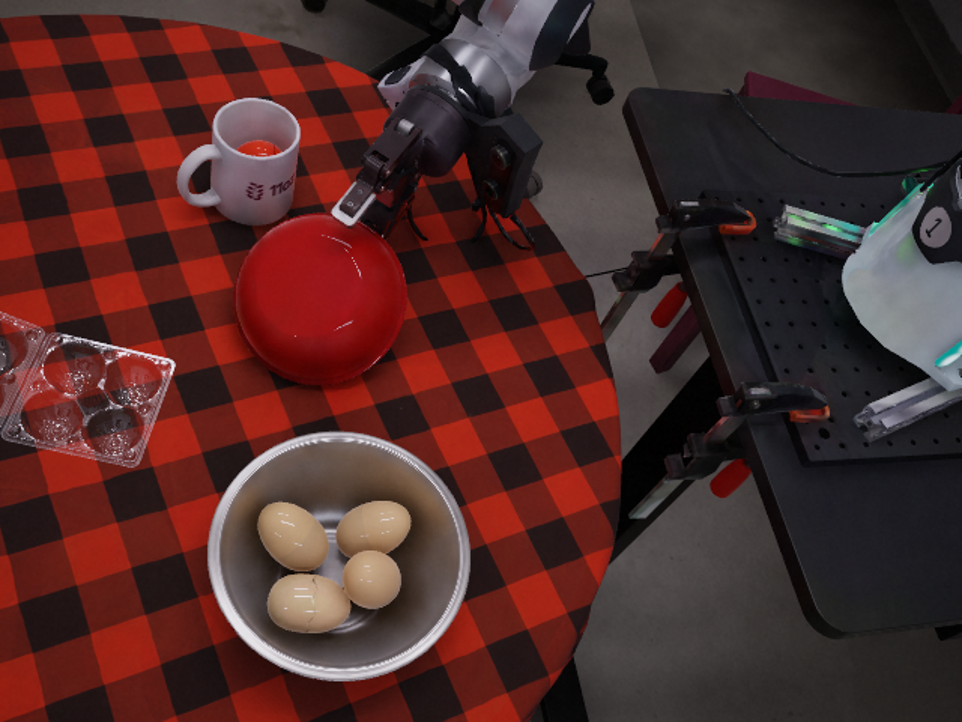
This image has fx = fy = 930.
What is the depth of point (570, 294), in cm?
100.9
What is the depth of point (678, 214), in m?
0.871
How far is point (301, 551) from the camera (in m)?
0.734
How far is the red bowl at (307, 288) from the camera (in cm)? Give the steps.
Physical size ≈ 15.9 cm
Edges: (258, 360), (381, 237)
Apparent size = sqrt((381 - 258)^2 + (360 - 237)^2) = 174 px
Depth = focal length * physical size / apparent size = 930 * 15.9 / 174 = 85.0 cm
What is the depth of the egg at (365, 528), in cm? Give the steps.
Physical size ≈ 6.2 cm
Edges: (335, 532), (410, 523)
Apparent size = sqrt((410 - 335)^2 + (532 - 523)^2) = 76 px
Depth = focal length * physical size / apparent size = 930 * 6.2 / 76 = 75.9 cm
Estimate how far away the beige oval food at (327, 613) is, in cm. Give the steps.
Physical size ≈ 3.8 cm
Edges: (324, 631), (335, 582)
Apparent size = sqrt((335 - 324)^2 + (631 - 582)^2) = 50 px
Depth = focal length * physical size / apparent size = 930 * 3.8 / 50 = 70.7 cm
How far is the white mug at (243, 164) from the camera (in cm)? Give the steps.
Physical size ≈ 12.2 cm
Edges: (224, 215), (268, 100)
Apparent size = sqrt((268 - 224)^2 + (215 - 100)^2) = 123 px
Depth = focal length * physical size / apparent size = 930 * 12.2 / 123 = 92.2 cm
